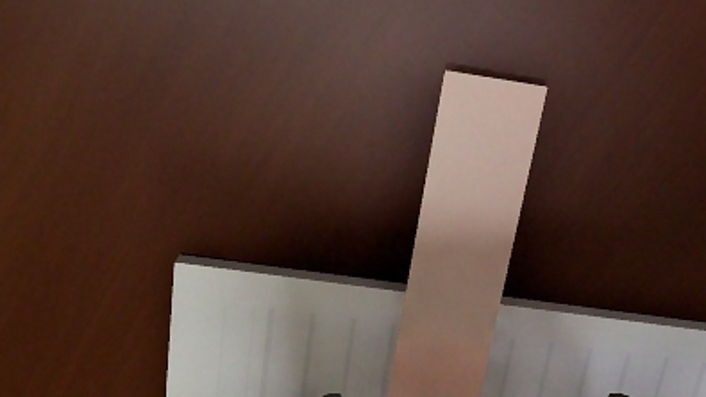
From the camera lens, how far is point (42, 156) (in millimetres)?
153

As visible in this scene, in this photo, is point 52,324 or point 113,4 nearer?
point 113,4

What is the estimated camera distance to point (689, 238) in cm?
15.1

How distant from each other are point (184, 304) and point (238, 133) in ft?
0.116

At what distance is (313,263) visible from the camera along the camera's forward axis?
0.157 meters

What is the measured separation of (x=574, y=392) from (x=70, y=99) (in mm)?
114

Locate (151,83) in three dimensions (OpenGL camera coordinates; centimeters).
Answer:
(-3.7, 2.1, -14.6)

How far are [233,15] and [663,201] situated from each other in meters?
0.089

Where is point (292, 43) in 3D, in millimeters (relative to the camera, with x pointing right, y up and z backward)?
(-11, 28, -142)

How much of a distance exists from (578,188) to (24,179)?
0.347 ft

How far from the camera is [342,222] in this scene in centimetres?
15.4

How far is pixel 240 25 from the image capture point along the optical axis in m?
0.142

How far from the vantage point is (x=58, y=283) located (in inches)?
6.37

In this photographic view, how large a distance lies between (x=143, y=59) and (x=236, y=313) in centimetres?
5.1

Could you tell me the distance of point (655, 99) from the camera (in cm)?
14.1

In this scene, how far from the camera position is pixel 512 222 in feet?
0.474

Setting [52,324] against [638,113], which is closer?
[638,113]

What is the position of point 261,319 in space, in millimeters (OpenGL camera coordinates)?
(-18, -24, -156)

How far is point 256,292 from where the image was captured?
154 mm

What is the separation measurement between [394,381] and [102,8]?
0.293ft
